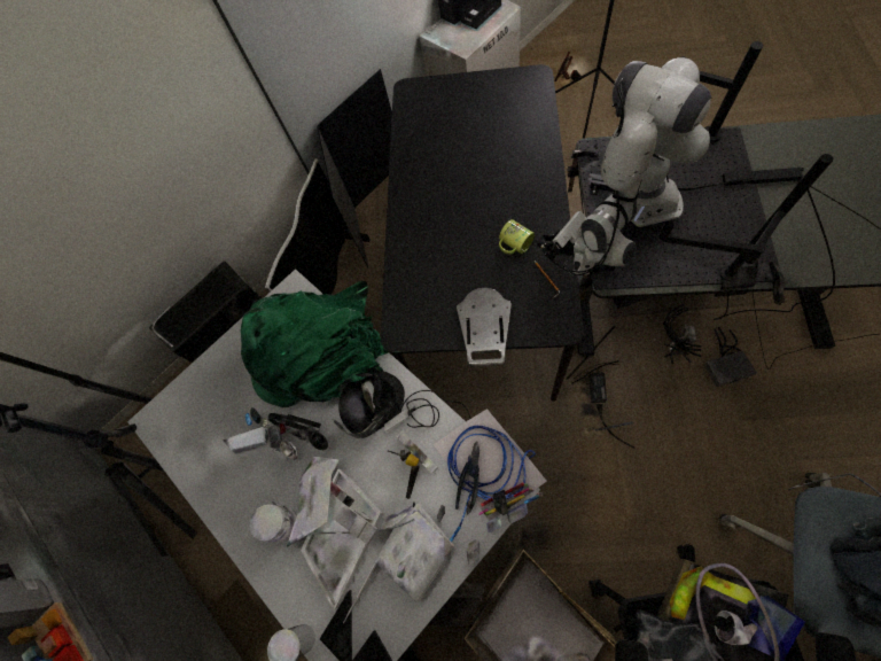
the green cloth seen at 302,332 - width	0.45 metres
